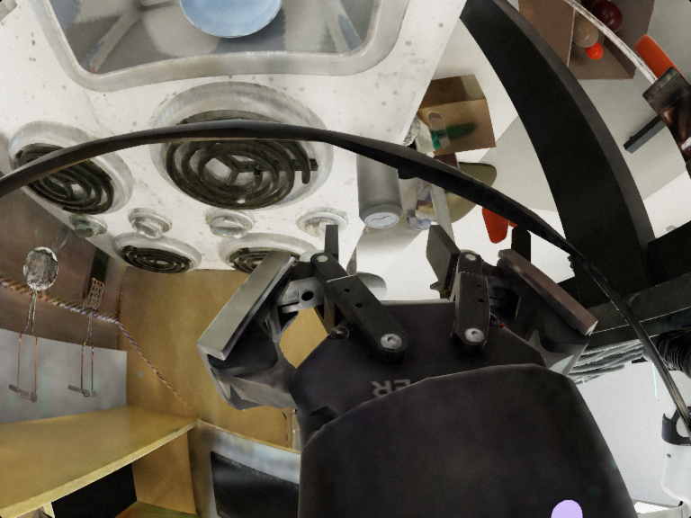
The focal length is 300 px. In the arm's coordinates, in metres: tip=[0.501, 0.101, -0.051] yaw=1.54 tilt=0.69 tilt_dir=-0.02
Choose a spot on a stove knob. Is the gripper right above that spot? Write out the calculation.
Stove knob: pixel (220, 226)
Where the gripper would land: (381, 217)
Gap right in the image ≈ -0.141 m
Gap up in the image ≈ -0.091 m
Image right, in the arm's axes = (cos(yaw), sin(yaw)) = (cos(1.54), sin(1.54)) = (0.031, 1.000)
Image up, in the arm's axes = (-sin(yaw), cos(yaw)) = (-1.000, 0.031)
Move = gap right × image right + gap up × image up = -0.141 × (0.031, 1.000) + (-0.091) × (-1.000, 0.031) = (0.087, -0.144) m
Target = tip + move = (0.501, 0.101) + (0.087, -0.144) = (0.588, -0.043) m
Length of the move = √(0.087² + (-0.144)²) = 0.168 m
Lined up (within 0.02 m)? 0.168 ≥ 0.02, so no
